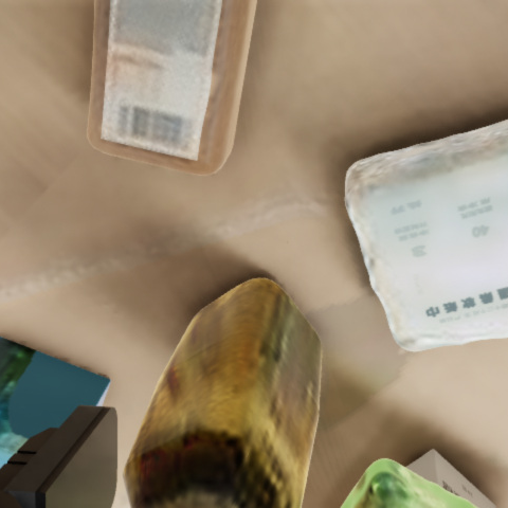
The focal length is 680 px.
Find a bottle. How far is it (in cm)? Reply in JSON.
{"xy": [239, 441], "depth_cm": 24.8}
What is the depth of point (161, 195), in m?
0.34
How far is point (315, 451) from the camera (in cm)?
40.5
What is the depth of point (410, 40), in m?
0.30
